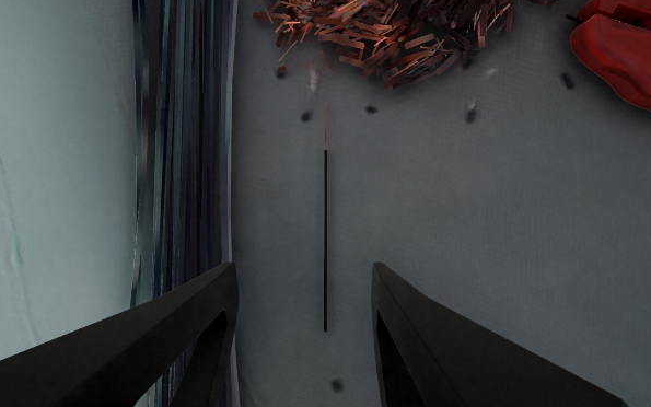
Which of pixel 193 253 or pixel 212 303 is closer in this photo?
pixel 212 303

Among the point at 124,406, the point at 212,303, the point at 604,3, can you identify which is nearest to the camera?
the point at 124,406

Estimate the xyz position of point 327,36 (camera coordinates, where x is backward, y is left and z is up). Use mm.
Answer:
(-157, -1, 63)

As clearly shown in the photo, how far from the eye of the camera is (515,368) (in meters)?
0.05

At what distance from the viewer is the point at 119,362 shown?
0.06 metres

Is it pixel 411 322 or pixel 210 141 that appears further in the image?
pixel 210 141

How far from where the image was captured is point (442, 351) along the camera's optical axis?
59 mm

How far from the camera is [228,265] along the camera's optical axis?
4.45 inches

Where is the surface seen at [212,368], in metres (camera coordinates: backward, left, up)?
(-0.101, 0.027, -0.040)

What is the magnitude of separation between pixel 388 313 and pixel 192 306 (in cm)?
4.1

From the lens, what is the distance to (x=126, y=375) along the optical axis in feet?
0.20

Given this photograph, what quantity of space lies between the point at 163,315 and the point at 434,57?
134mm

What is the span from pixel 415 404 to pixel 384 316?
2.1 centimetres

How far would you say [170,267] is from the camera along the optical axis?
0.527 feet

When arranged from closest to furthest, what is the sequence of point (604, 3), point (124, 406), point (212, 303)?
point (124, 406) < point (212, 303) < point (604, 3)

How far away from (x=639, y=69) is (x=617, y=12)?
0.02 metres

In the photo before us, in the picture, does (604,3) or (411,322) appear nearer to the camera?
(411,322)

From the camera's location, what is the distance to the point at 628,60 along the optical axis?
14.2 centimetres

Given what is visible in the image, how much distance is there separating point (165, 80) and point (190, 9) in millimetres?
28

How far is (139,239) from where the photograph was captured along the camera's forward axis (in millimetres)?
158

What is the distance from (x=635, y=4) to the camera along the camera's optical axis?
0.14m

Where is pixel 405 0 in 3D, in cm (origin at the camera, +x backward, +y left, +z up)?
(-16.0, -3.1, 7.8)
